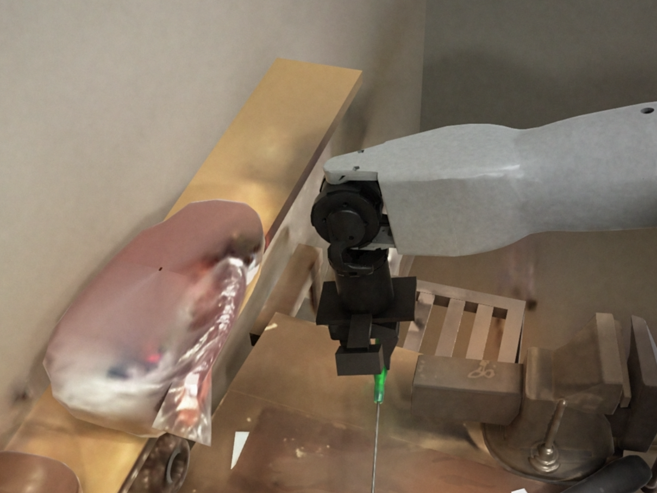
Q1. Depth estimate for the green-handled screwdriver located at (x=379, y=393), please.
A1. ~83.1 cm

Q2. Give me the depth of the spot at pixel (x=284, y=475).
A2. ~89.4 cm

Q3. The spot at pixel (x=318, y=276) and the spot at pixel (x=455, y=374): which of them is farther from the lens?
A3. the spot at pixel (x=318, y=276)

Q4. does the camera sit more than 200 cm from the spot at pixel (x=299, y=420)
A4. no

